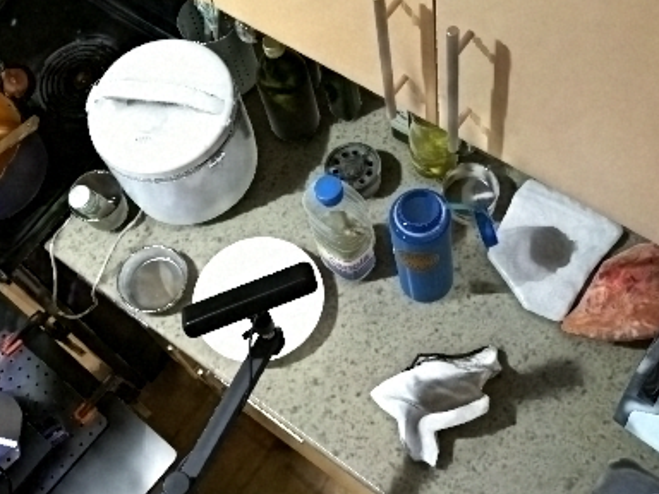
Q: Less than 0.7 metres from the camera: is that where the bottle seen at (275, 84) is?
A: no
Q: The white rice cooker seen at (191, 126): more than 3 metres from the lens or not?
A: no
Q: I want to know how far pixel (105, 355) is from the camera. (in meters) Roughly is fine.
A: approximately 2.2 metres
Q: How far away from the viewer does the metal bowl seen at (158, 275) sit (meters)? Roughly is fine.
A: approximately 1.7 metres
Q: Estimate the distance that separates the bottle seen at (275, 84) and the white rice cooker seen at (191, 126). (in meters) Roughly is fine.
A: approximately 0.2 metres
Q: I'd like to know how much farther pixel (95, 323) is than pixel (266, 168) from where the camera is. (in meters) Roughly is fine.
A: approximately 0.3 metres
